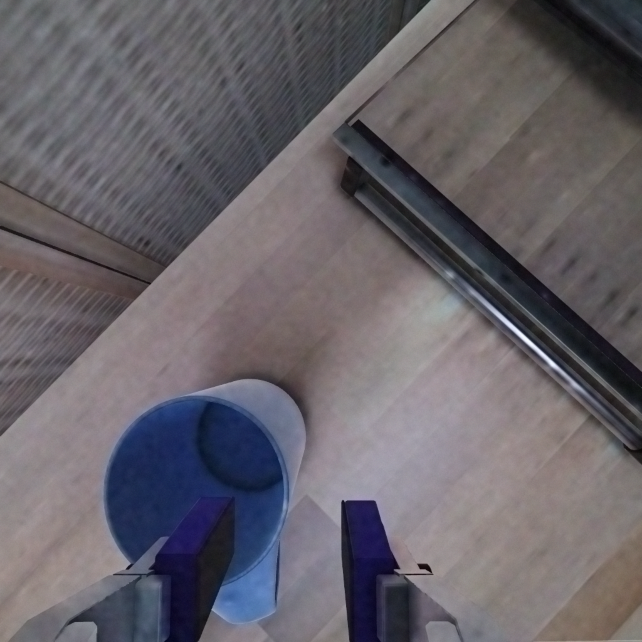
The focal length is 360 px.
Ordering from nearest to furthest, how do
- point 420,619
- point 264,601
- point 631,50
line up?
1. point 420,619
2. point 264,601
3. point 631,50

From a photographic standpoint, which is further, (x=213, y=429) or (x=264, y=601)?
(x=213, y=429)

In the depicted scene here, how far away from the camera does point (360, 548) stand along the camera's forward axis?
0.09m

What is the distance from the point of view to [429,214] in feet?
0.69

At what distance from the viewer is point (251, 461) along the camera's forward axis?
246 mm

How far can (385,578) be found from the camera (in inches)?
3.22

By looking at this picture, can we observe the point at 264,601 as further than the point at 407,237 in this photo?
No

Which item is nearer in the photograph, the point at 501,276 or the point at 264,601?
the point at 264,601

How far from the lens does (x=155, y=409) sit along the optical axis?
153mm

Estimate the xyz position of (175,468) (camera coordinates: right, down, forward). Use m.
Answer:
(-0.085, 0.087, 0.211)

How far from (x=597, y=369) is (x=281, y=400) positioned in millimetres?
180

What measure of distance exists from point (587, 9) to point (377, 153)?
168 millimetres

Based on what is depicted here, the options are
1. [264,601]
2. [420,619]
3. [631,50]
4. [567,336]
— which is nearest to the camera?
[420,619]

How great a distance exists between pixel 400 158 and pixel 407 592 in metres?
0.21

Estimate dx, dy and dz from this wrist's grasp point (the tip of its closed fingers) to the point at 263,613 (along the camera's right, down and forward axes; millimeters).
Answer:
(-16, 66, 45)

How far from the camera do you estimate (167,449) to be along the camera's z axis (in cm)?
20.4

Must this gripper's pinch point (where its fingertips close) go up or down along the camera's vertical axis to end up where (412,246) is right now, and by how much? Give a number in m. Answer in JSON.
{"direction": "up", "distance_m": 0.118}

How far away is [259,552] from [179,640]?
0.07 m

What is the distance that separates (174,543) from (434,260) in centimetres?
20.8

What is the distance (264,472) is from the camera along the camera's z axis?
0.803 feet

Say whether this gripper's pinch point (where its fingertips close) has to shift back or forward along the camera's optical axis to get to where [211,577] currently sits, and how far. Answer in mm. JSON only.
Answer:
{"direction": "back", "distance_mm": 26}

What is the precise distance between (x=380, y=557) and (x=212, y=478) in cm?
18.4

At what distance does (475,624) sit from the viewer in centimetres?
6.6

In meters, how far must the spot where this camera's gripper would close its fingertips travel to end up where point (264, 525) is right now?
0.07

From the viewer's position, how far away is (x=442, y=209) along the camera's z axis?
0.697 feet

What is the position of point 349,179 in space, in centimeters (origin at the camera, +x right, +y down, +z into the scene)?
(1.9, -9.2, 23.5)

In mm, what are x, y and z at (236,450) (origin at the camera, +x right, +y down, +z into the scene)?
(-58, 89, 247)
